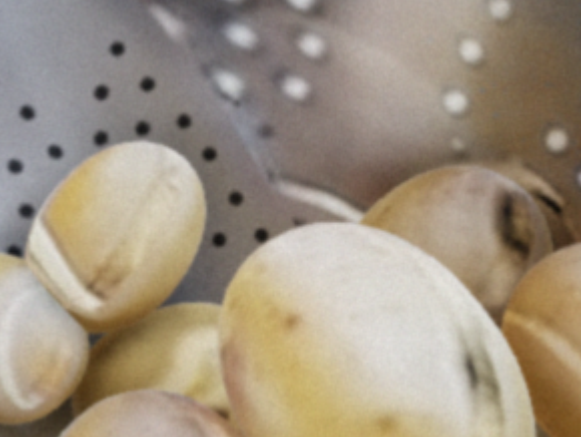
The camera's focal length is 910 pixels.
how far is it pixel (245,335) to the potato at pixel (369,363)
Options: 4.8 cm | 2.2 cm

2.2 cm

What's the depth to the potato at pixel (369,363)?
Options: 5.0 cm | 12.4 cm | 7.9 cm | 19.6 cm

12.4 cm

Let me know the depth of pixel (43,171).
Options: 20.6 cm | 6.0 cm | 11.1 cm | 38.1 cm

20.6 cm

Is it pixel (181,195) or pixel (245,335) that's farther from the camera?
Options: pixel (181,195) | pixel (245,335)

pixel (181,195)

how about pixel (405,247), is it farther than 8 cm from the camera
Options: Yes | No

Yes

